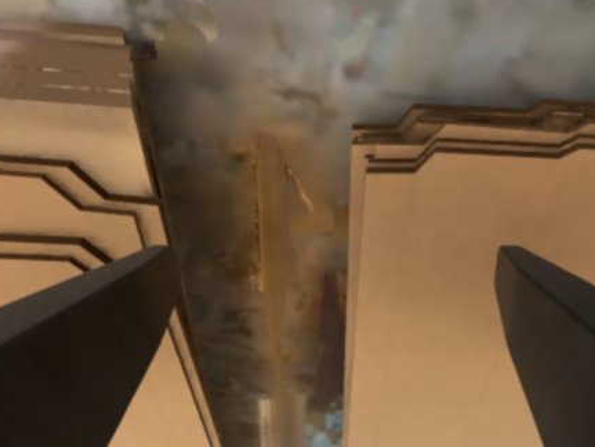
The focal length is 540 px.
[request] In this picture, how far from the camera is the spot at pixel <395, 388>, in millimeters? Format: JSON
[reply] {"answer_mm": 239}
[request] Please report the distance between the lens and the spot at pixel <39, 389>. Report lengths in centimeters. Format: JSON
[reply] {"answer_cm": 7.9}
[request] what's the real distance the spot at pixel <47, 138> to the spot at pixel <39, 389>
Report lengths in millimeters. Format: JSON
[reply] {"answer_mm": 85}
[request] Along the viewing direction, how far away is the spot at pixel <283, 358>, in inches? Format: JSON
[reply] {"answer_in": 10.9}
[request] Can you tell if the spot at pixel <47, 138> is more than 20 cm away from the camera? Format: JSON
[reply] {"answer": false}
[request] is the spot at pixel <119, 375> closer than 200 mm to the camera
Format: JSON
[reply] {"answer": true}
